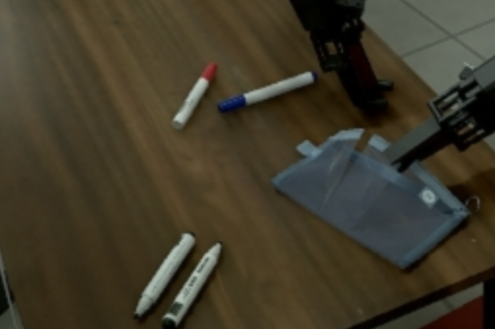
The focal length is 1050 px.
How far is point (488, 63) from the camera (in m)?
1.228
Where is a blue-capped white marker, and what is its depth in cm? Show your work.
Position in the image: (293, 82)
Edge pixels: (245, 99), (317, 75)
Size in pixels = sqrt((317 - 245)**2 + (99 - 75)**2) = 76 px
Real size ~ 11.1 cm
Distance = focal length * real size / size in pixels = 1050 * 11.1 / 76 = 153.4 cm
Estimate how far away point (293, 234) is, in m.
1.250
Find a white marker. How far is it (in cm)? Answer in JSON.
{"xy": [213, 254], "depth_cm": 121.0}
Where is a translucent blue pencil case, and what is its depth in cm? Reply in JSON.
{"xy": [369, 191], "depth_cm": 126.0}
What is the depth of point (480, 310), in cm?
207.8
